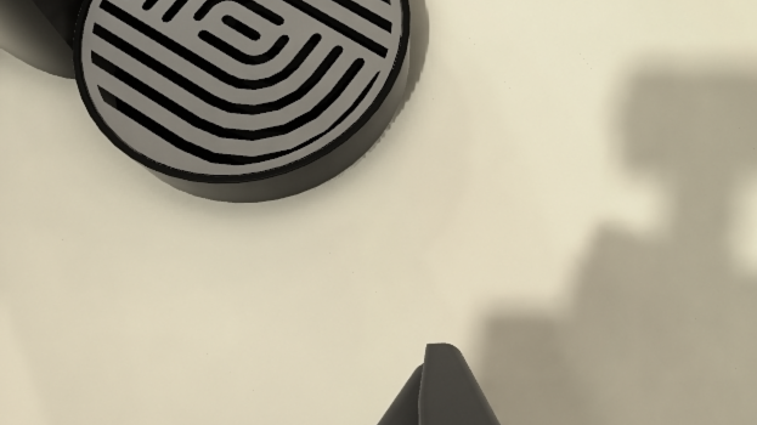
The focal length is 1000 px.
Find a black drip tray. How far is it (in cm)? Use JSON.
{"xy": [282, 102], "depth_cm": 33.6}
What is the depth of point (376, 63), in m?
0.314
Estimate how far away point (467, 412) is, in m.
0.083
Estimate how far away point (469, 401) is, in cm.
8.6
